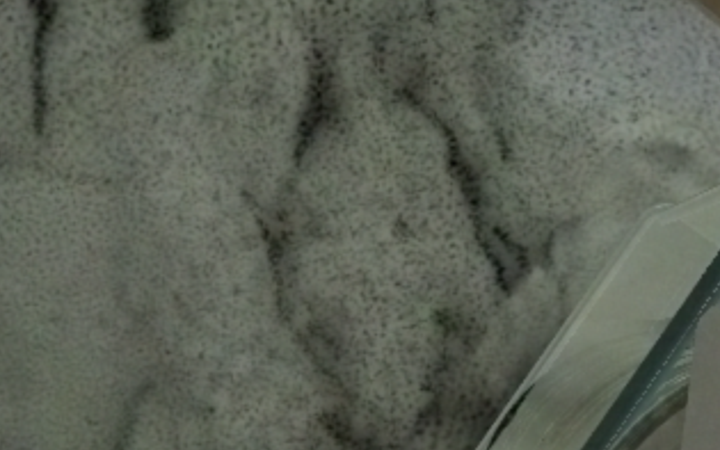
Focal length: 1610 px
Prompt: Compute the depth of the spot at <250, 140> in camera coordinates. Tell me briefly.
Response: Roughly 352 mm from the viewpoint.

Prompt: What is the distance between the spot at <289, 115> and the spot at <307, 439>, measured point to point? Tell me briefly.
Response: Straight line: 71 mm.

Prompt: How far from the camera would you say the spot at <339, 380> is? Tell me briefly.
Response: 349 mm from the camera.

